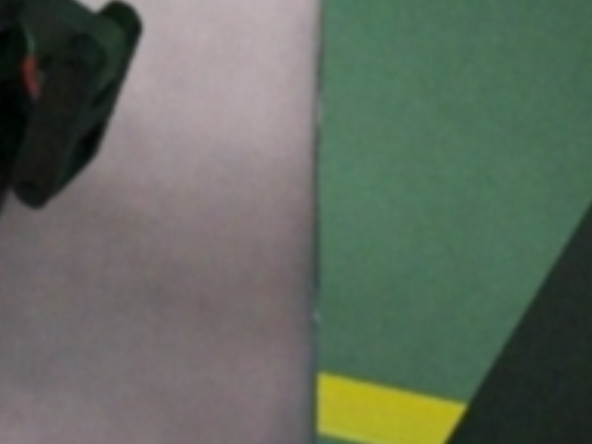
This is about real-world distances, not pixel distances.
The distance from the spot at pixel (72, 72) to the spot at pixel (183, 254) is 163 mm.
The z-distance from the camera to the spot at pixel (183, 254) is 890 mm.
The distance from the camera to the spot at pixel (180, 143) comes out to 918 mm.
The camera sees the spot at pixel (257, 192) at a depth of 915 mm.
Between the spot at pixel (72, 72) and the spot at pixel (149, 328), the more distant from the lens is the spot at pixel (149, 328).
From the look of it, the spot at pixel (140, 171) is 906 mm from the camera.
